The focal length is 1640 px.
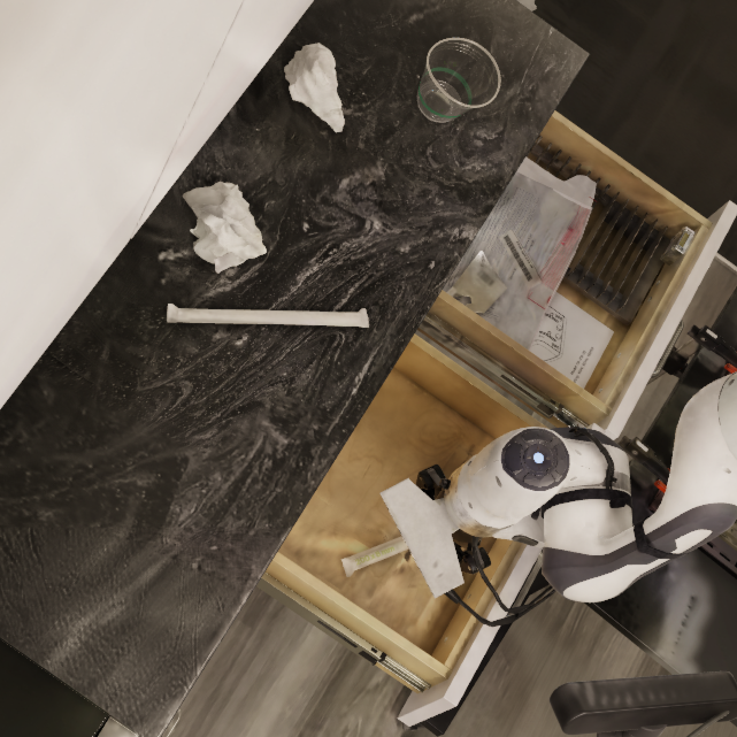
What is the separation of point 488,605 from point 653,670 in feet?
3.365

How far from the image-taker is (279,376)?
187.4 centimetres

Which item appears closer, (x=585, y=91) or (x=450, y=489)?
(x=450, y=489)

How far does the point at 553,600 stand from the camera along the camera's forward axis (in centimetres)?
285.2

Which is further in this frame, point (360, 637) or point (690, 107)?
point (690, 107)

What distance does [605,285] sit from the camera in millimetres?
2212

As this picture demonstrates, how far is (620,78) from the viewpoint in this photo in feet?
10.814

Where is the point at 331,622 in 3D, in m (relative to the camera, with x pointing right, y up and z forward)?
(-0.043, -0.296, 1.912)

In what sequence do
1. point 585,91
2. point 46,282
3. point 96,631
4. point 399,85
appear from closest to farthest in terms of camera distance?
point 46,282 → point 96,631 → point 399,85 → point 585,91

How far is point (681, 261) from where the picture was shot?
220.7 centimetres

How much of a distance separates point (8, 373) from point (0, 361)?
0.292 feet

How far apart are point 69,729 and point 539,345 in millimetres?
1024

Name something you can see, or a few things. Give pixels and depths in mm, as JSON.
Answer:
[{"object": "clear plastic cup", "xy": [442, 97], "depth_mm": 1995}, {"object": "white crumpled tissue", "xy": [308, 83], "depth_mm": 1972}, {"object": "white wrapped straw", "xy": [210, 317], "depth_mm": 1859}, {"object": "black slotted rack", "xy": [577, 277], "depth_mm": 2222}]

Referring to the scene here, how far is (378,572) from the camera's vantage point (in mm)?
1996

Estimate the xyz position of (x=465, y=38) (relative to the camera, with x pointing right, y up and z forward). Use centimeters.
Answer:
(12.5, 42.6, 212.2)

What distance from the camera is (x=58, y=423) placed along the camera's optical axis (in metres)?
1.770

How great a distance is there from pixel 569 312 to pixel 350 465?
395 millimetres

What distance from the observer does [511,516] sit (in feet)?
5.788
